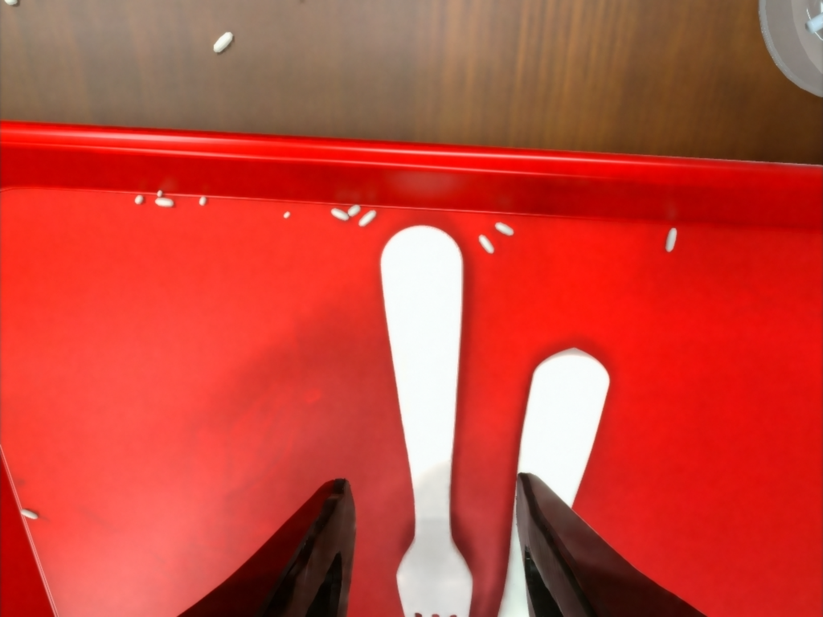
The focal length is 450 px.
Q1. left or right for the white spoon seen at column 546, row 453
A1. Right

Q2. Align with the surface at column 555, row 97: left or right?
A2. Right

Q3. The gripper should point straight at the surface at column 132, row 288. How far must it move in each in-plane direction in mm?
A3. Left: 85mm, up: 30mm

Q4. Relative to the gripper, is the surface at column 473, row 132 on the left? Yes or no?
A4. No

Q5. Along the approach vector, what's the offset from the TCP to the white spoon seen at column 546, row 453 in mm?
A5. 39mm

